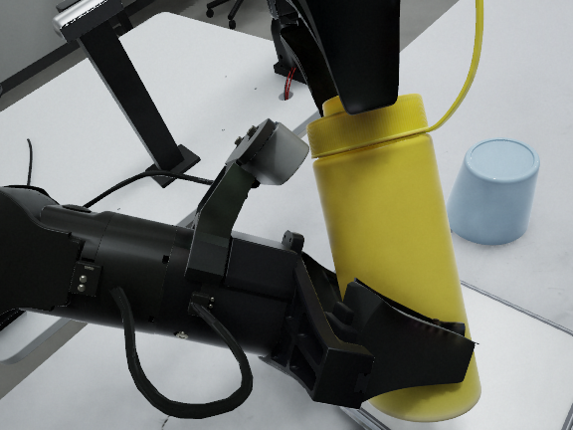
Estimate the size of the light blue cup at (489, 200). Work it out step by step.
Actual size ≈ 10.2 cm
Edges: (481, 244), (502, 137)
Size in the image = √((502 − 481)² + (244 − 137)²) = 109 px
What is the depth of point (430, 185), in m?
0.184
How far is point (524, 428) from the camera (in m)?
0.248
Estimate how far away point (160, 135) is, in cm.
54.7
